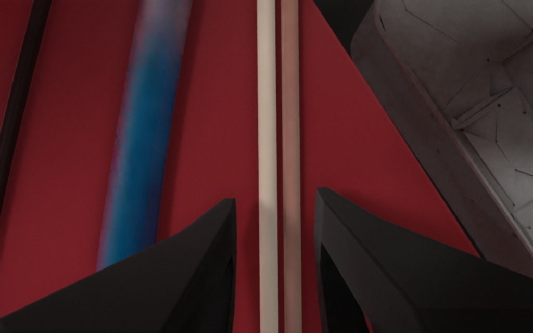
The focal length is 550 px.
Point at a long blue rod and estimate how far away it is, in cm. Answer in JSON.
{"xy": [160, 50], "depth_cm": 13.7}
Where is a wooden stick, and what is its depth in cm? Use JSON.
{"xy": [294, 173], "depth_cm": 14.0}
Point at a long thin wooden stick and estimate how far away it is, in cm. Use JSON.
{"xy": [268, 258], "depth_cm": 13.9}
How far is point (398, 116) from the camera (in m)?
0.787
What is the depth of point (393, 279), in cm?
6.3
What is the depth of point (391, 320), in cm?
6.3
